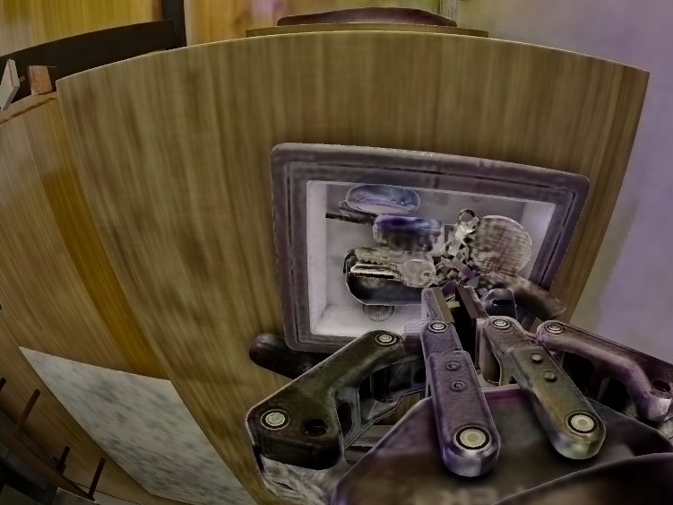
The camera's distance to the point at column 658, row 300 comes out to 6.0 inches.
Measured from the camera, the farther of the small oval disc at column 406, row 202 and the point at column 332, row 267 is the point at column 332, row 267.
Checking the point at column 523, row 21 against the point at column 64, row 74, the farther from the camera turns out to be the point at column 64, row 74.
